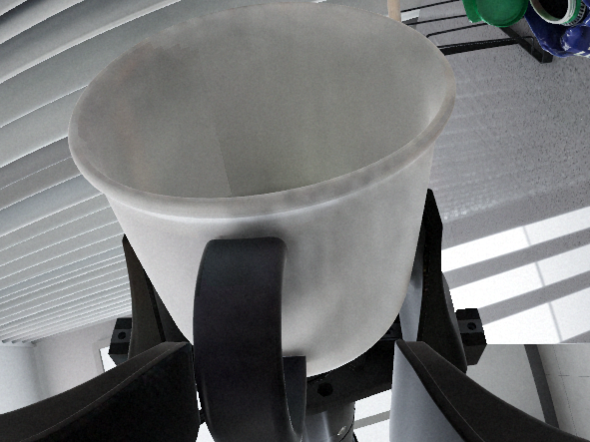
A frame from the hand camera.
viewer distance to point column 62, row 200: 112.7 centimetres
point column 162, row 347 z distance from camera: 8.8 centimetres
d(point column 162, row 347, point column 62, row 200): 119.6 centimetres
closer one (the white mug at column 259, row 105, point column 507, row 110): the white mug at column 259, row 105
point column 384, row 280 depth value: 11.7 centimetres
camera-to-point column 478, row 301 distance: 98.3 centimetres
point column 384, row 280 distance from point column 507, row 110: 60.3 centimetres
